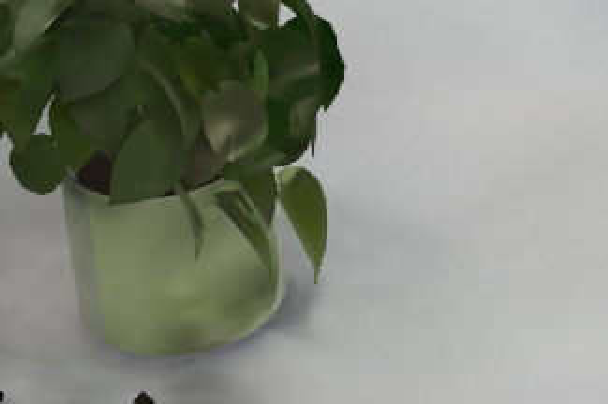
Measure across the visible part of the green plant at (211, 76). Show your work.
True size ~ 24.4 cm
Edge pixels: (9, 161), (332, 26)
Size in the image = sqrt((332 - 9)**2 + (161 - 26)**2) = 350 px
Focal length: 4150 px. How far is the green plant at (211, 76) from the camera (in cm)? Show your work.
Depth = focal length * true size / size in the image = 4150 * 24.4 / 350 = 289.3 cm
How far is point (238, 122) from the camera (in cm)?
266.2
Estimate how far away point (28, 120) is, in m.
2.657
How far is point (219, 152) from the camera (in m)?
2.658
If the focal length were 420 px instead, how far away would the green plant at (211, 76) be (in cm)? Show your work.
Depth = focal length * true size / size in the image = 420 * 24.4 / 350 = 29.3 cm
